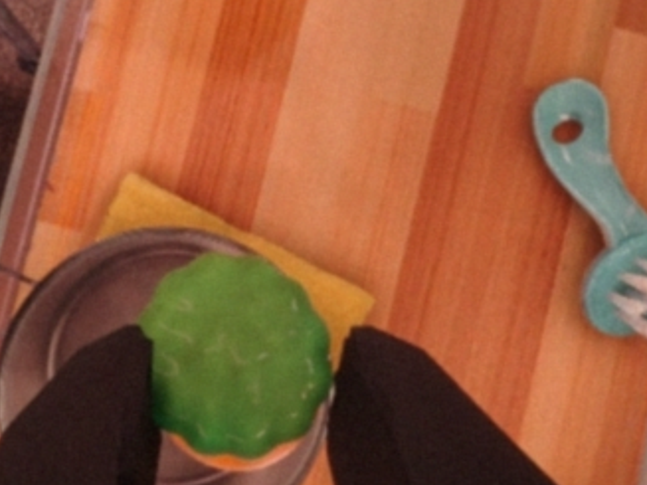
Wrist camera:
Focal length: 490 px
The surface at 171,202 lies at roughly 164 mm from the camera.
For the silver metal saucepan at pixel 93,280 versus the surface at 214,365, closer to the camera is the surface at 214,365.
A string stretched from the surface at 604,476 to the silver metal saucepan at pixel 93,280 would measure 204 mm.
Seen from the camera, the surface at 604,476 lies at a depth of 214 mm.
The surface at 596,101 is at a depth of 204 mm.
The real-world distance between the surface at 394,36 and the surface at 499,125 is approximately 52 mm.
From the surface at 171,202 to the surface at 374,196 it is 76 mm.
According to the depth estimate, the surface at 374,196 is 191 mm from the camera.
